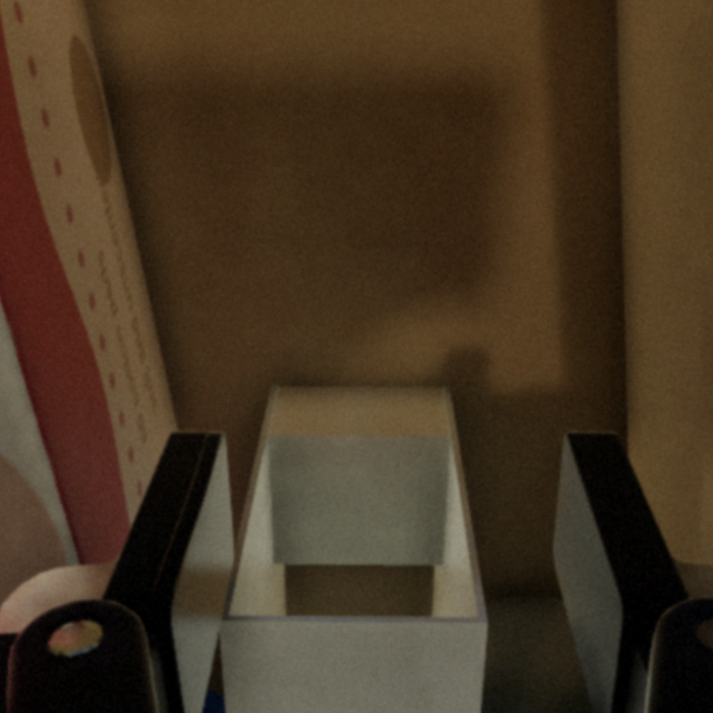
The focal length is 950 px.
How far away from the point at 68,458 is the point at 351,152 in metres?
0.077

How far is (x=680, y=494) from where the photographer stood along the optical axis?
163 millimetres

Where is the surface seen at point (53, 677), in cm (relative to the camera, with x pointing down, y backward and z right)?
(2.8, -8.2, -2.6)

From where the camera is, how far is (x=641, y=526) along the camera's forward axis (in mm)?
106

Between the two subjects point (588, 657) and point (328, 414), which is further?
point (328, 414)

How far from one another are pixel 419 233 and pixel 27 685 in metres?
0.119

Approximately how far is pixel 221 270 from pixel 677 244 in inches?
3.33

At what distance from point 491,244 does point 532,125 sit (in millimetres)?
23

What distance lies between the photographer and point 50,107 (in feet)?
0.460

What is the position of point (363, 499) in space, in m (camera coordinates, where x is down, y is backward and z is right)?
(0.027, -0.181, 0.001)

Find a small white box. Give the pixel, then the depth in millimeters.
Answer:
(376, 465), 178 millimeters

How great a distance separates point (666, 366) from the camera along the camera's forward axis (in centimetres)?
16.2

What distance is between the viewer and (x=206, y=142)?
17.4 cm

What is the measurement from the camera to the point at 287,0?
0.536 ft

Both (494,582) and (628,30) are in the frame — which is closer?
(628,30)

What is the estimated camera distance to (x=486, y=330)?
0.189 metres

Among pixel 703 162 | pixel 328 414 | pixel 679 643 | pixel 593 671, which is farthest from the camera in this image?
pixel 328 414

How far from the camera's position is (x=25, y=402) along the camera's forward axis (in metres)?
0.121
